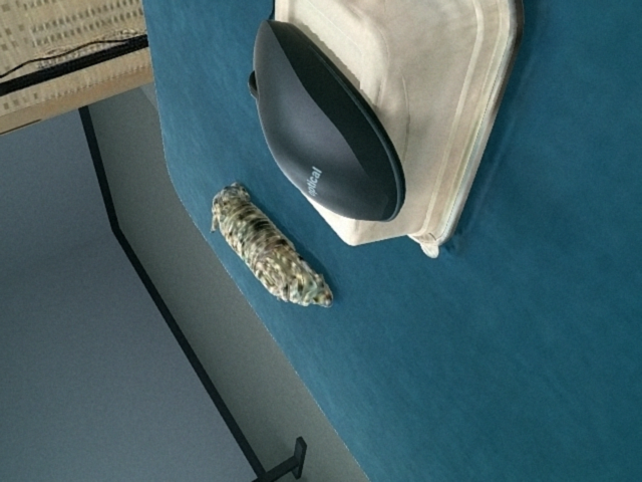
does the camera sit more than 60 cm from the spot at (x=443, y=74)
Write 1 for yes and 0 for no. -> 0
If I'm looking through this camera, how far away is the black mouse near (x=328, y=146)? (Unit: cm) Round it. -> 29 cm
Is the spot at (x=379, y=193) more remote from the camera than the spot at (x=73, y=85)? Write 1 for yes and 0 for no. -> 0
Calculate the distance from the light stand near (x=97, y=55) to the black mouse near (x=328, y=146). (Unit: cm) Round it. -> 98 cm
